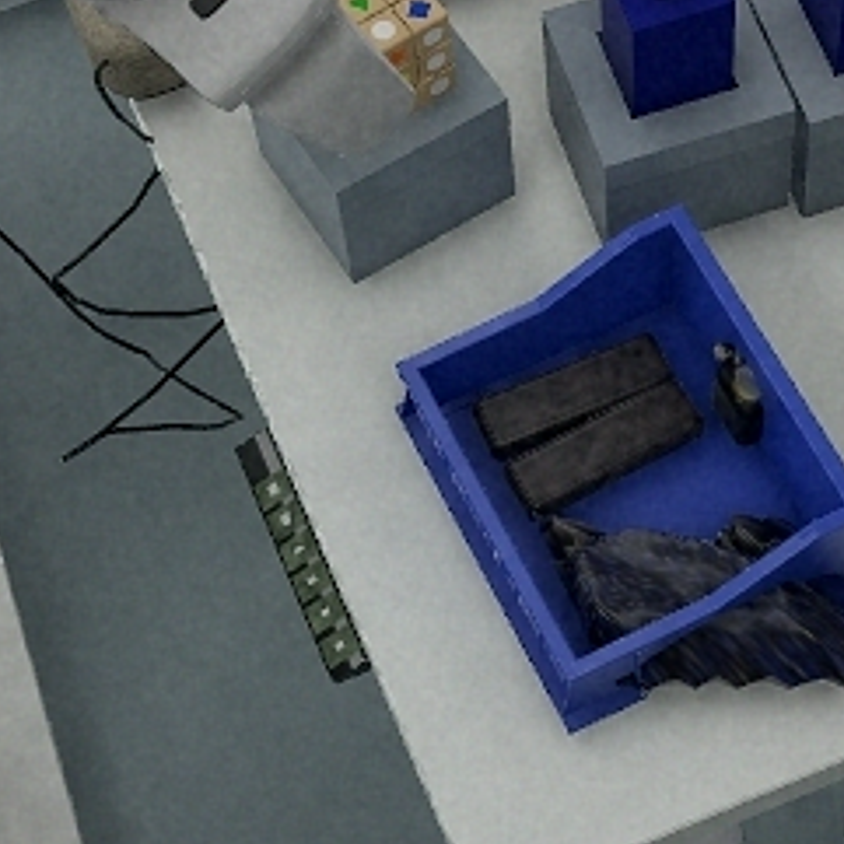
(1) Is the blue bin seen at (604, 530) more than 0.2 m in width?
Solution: No
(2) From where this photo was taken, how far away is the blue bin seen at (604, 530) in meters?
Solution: 1.22 m
